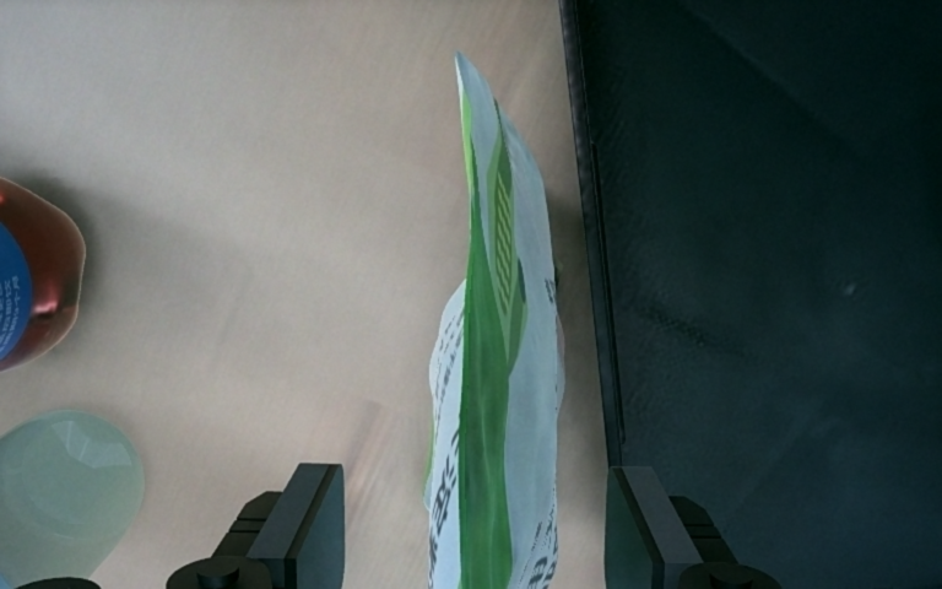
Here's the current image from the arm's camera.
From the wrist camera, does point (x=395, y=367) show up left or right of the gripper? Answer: Left
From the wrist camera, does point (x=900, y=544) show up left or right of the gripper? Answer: Right
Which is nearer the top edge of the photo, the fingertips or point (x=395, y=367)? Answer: Point (x=395, y=367)
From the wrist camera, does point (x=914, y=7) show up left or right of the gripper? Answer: Right
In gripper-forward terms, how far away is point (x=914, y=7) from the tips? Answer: Approx. 0.18 meters
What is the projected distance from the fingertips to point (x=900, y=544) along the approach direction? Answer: Approx. 0.18 meters
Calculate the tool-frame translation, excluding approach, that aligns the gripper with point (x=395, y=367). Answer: Left 0.03 meters, down 0.02 meters
